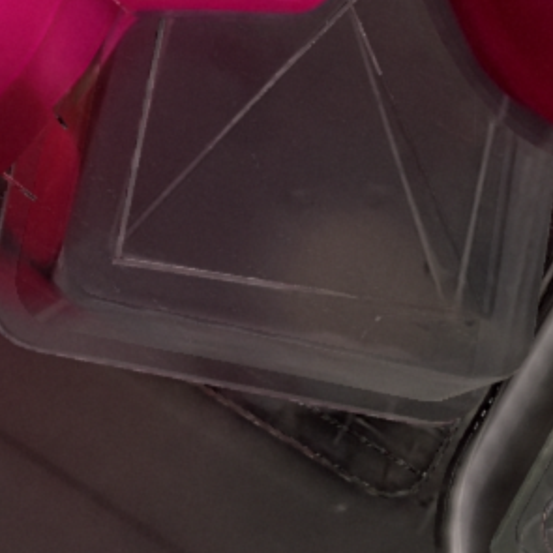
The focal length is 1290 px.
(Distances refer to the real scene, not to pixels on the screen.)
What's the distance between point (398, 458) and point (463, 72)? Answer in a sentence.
A straight line from point (398, 458) to point (463, 72) would be 0.270 m long.
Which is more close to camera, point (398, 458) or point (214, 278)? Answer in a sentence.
Of point (398, 458) and point (214, 278), nearest the camera position is point (214, 278).
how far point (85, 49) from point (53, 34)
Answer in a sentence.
Between point (85, 49) and point (53, 34), the distance is 0.020 m.
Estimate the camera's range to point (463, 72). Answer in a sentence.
Relative to the camera, point (463, 72) sits at a depth of 0.466 m.
